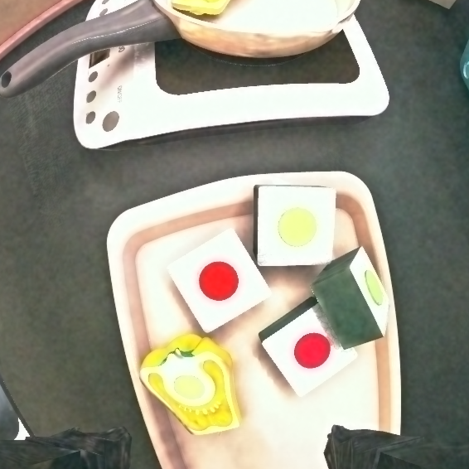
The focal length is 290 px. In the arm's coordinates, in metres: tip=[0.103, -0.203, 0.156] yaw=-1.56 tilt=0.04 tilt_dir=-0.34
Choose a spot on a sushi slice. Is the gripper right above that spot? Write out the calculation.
Sushi slice: at (345, 289)
Where the gripper would land: (229, 376)
Offset right in the image: about 0.050 m
Offset up in the image: about 0.042 m
Image right, in the arm's axes = (cos(yaw), sin(yaw)) = (cos(-1.56), sin(-1.56)) = (0.011, -1.000)
Image up, in the arm's axes = (-sin(yaw), cos(yaw)) = (1.000, 0.011)
Move = offset right * image right + offset up * image up = 0.050 * (0.011, -1.000) + 0.042 * (1.000, 0.011) = (0.043, -0.050) m
Goal = tip + move = (0.103, -0.203) + (0.043, -0.050) = (0.146, -0.253) m
Length of the move = sqrt(0.043^2 + (-0.050)^2) = 0.066 m
Lined up (within 0.02 m)? 0.066 >= 0.02, so no
